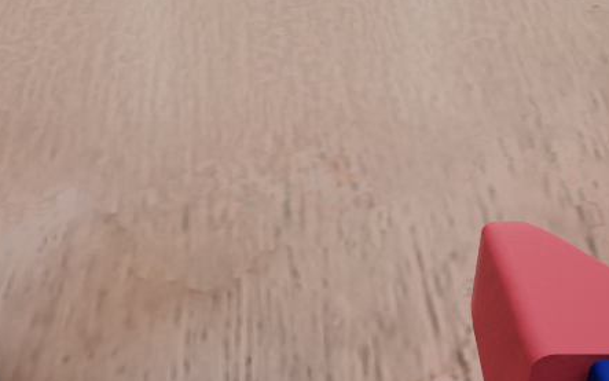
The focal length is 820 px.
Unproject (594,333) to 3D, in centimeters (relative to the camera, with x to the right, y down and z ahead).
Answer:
(2.2, 1.1, 6.2)

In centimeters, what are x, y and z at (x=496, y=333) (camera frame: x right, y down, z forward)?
(1.7, 1.3, 7.2)

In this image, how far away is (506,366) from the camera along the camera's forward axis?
68 millimetres

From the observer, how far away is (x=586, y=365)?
0.061 meters

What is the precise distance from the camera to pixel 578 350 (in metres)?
0.061

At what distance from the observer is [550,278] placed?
0.069 m

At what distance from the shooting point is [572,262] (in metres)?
0.072

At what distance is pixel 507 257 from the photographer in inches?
2.85

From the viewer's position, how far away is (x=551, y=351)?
0.198 feet

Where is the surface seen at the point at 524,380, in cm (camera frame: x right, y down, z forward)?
(1.7, 1.4, 6.3)

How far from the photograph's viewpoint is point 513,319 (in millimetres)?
66

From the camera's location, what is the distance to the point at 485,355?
76 millimetres

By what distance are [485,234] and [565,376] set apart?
20 mm
